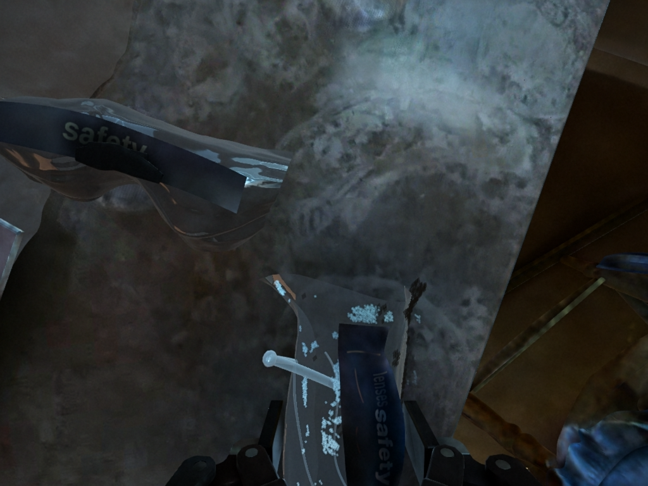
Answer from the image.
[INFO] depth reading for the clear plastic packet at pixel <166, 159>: 14 cm.
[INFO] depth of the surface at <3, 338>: 20 cm.
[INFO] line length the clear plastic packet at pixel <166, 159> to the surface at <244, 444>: 13 cm.
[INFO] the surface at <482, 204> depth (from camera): 19 cm.
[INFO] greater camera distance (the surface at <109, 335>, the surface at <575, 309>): The surface at <575, 309>.
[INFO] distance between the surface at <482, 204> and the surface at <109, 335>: 24 cm.
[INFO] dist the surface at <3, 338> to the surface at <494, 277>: 30 cm.
